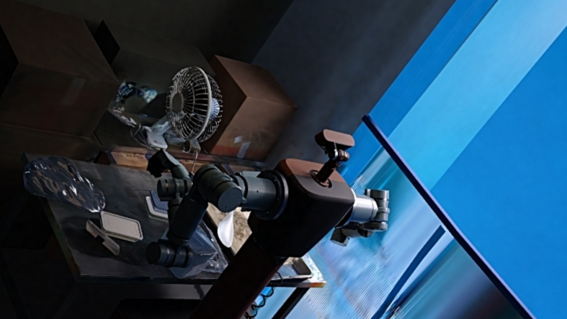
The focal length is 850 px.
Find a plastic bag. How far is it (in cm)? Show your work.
Location: (65, 187)
Edges: (24, 168), (102, 192)
Size in pixels = √((102 − 24)² + (192 − 168)²) = 82 px
Real size ≈ 29.2 cm
Depth = focal length × real size ÷ size in pixels = 850 × 29.2 ÷ 82 = 302.7 cm
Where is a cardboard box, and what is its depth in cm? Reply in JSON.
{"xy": [141, 161], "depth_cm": 346.5}
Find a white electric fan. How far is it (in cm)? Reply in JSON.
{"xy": [184, 95], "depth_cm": 347.0}
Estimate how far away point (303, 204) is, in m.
2.760
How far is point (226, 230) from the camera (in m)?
3.222
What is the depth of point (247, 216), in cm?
356.6
